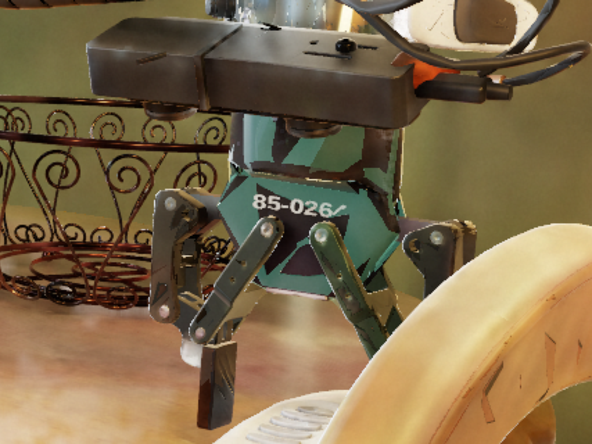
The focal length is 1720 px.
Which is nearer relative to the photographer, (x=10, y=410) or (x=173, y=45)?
(x=173, y=45)

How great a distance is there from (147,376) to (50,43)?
1.319 m

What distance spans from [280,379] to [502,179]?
1234 millimetres

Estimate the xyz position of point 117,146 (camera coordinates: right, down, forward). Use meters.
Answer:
(-0.104, -0.044, 1.001)

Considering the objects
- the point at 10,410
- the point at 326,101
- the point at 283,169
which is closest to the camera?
the point at 326,101

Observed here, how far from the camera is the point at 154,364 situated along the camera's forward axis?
948 millimetres

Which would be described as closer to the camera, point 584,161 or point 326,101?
point 326,101

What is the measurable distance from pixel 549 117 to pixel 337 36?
149.2 cm

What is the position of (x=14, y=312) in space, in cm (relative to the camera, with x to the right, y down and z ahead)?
(-17.4, 5.6, 106.0)

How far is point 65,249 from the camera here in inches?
48.57

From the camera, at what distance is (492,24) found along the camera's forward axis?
72.0cm

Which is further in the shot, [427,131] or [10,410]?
[427,131]

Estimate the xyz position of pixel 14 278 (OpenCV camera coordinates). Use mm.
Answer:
(-174, 35, 1061)

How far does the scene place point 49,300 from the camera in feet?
3.632

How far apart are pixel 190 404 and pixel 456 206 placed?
1.306m

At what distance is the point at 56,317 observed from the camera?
1056 millimetres

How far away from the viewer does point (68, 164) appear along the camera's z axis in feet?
7.204

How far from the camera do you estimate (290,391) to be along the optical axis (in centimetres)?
90.6

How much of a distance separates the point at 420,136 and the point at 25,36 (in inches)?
20.36

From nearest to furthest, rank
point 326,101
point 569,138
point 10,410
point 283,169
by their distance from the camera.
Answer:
1. point 326,101
2. point 283,169
3. point 10,410
4. point 569,138

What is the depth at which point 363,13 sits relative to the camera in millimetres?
609

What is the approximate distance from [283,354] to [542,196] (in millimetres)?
1178

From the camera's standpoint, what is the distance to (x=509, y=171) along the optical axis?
2.127 m
